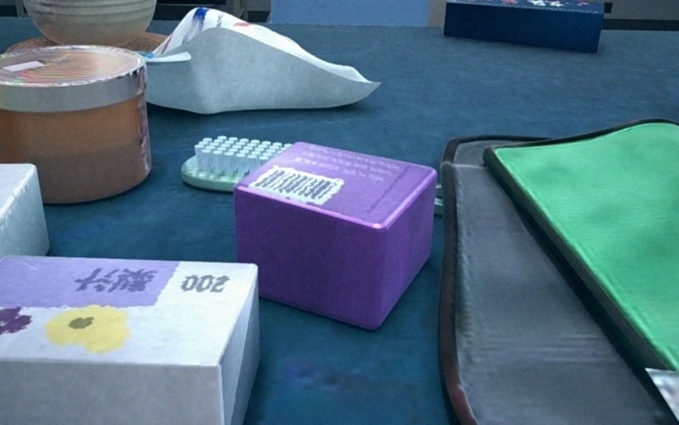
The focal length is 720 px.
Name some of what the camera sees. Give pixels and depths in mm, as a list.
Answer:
- small purple box (356,248): 264 mm
- white flour bag (233,64): 496 mm

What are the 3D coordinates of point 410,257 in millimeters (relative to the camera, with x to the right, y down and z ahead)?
(29, 19, 297)

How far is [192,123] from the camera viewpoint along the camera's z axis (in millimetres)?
496

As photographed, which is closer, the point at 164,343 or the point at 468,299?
the point at 164,343

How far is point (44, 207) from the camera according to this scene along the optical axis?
0.37m

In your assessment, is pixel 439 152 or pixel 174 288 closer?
pixel 174 288

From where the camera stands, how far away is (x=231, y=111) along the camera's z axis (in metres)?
0.52

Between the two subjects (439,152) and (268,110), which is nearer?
(439,152)

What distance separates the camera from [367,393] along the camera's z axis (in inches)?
9.67

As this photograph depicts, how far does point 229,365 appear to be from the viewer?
20.0cm

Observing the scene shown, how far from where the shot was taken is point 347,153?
1.047 feet

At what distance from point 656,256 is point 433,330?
0.348 feet

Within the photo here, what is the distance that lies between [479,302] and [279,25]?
23.00 inches

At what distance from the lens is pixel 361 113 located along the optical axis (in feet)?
1.73

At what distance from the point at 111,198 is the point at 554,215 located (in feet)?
0.75

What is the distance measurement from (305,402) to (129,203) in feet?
0.60

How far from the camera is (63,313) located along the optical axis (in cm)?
20.9

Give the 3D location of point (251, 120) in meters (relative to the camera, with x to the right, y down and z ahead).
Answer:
(-0.062, -0.065, 0.505)
